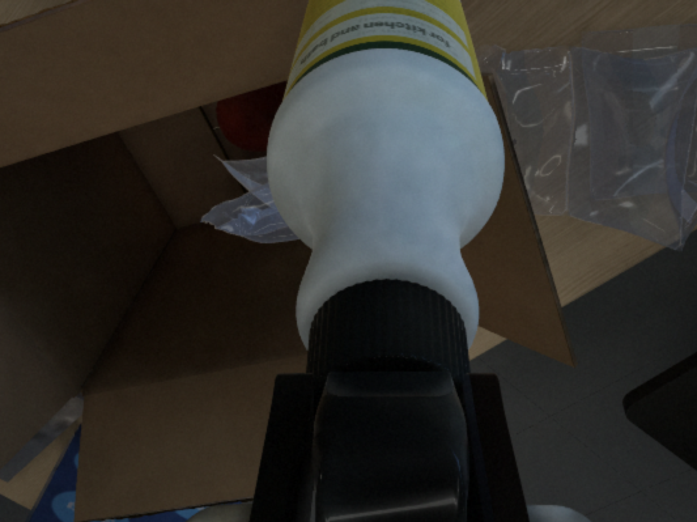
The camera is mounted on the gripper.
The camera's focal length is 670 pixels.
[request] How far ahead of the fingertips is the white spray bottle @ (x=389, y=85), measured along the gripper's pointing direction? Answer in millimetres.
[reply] That'd be 74 mm.
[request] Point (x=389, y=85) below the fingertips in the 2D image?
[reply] No.
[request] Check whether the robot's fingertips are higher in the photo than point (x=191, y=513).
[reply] Yes.
